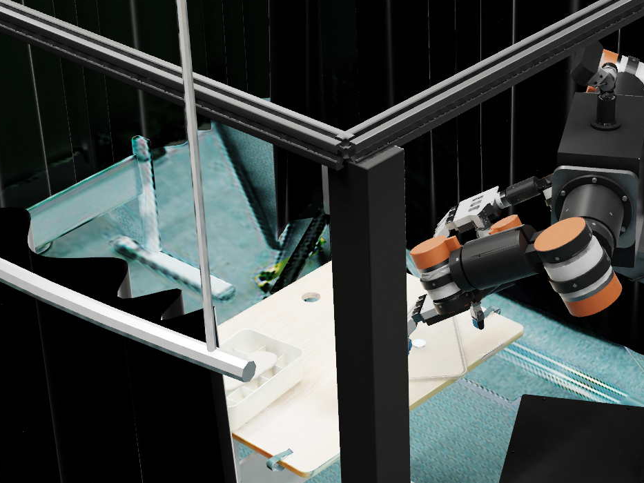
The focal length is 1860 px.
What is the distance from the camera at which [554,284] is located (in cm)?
386.1

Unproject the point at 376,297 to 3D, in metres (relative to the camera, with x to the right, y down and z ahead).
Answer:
(0.080, 0.083, 2.735)

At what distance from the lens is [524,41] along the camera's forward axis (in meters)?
2.887

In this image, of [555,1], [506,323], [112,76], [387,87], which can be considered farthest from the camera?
[387,87]

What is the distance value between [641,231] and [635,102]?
0.301 m

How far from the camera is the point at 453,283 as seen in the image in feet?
13.058

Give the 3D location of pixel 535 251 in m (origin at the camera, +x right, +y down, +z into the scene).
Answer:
(0.440, 0.021, 3.848)

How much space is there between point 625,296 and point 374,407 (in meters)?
2.990

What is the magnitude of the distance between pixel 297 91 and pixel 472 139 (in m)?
0.672

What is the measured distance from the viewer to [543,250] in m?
3.824

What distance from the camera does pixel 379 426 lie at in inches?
112.32

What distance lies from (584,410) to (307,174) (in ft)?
6.095

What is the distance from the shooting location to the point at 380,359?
2.795 meters

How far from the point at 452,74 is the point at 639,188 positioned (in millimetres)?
1818

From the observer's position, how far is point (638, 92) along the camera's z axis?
447.6 centimetres

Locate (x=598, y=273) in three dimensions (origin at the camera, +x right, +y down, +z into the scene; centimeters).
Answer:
(56.8, 6.6, 382.8)

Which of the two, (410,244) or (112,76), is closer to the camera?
(112,76)

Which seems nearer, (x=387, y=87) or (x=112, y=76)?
(x=112, y=76)

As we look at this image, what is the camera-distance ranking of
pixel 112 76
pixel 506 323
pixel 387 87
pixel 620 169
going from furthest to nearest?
pixel 387 87 → pixel 506 323 → pixel 620 169 → pixel 112 76

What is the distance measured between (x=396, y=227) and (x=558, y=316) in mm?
3290

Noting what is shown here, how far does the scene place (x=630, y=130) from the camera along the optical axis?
164.25 inches

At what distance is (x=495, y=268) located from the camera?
389.3cm

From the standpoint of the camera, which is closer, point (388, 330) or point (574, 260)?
point (388, 330)
